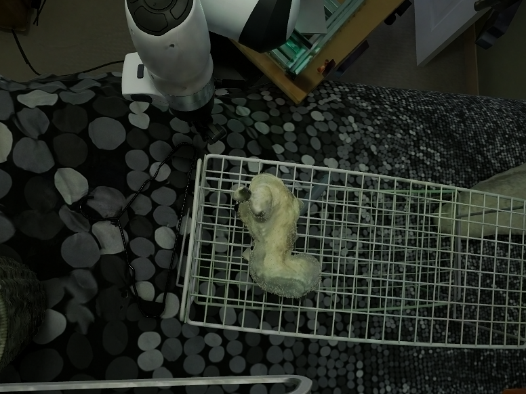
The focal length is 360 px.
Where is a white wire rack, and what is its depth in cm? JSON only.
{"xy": [199, 204], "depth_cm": 52.6}
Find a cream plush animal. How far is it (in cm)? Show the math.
Pixel: (278, 225)
Opposite edges: (258, 174), (294, 297)
Size in the image = sqrt((294 - 258)**2 + (297 - 174)**2) = 128 px
Physical size ~ 16.9 cm
Depth = focal length * physical size / size in the image = 360 * 16.9 / 128 = 47.5 cm
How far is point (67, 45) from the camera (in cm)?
162.1
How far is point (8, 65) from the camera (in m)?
1.571
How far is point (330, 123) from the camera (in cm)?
96.3
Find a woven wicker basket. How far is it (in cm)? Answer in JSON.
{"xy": [19, 302], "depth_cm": 61.0}
